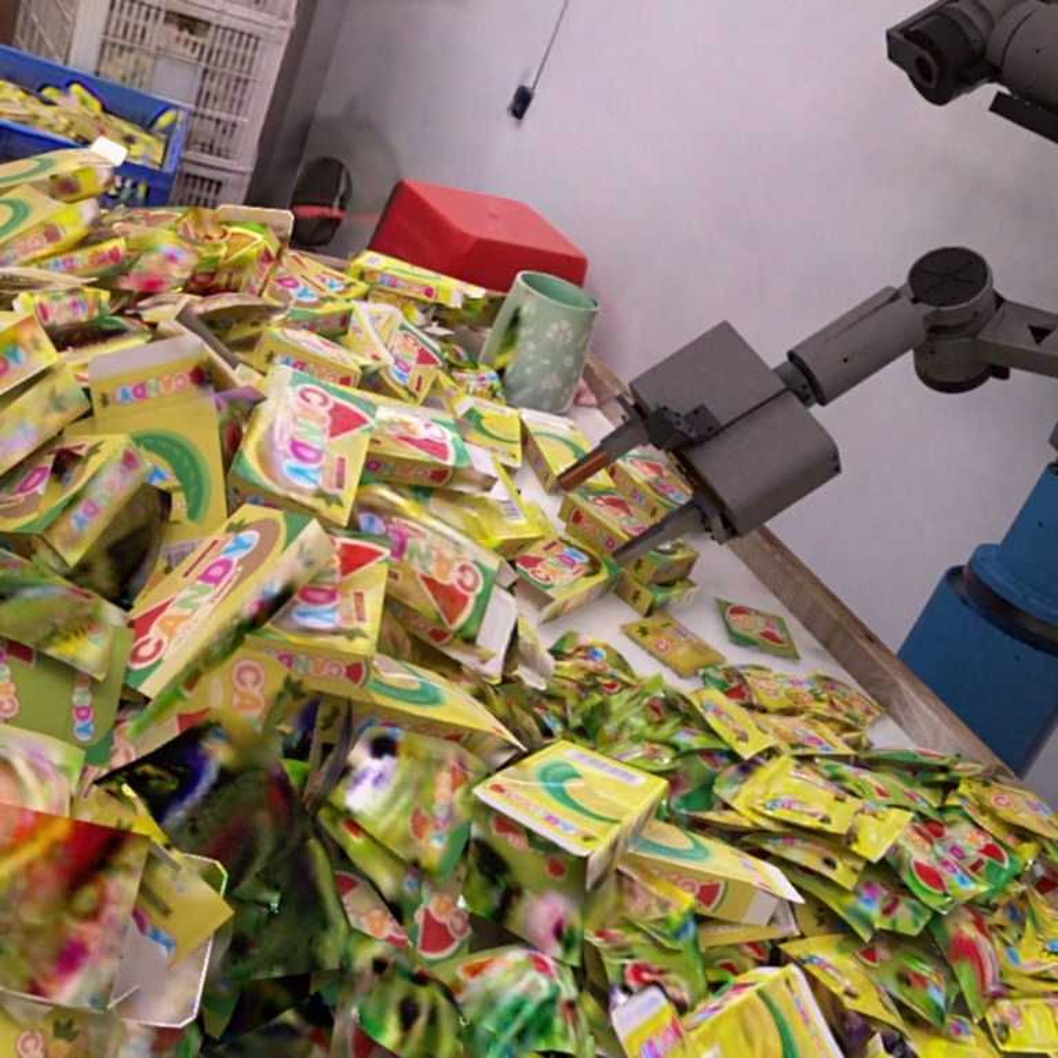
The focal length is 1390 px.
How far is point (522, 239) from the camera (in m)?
2.29
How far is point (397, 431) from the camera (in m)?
0.70
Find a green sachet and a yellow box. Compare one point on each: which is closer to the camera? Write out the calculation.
Green sachet: pixel (750, 631), depth ≈ 101.2 cm
Yellow box: pixel (438, 294), depth ≈ 126.0 cm
Depths: 101.2 < 126.0
Answer: green sachet
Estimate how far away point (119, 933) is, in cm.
43.0
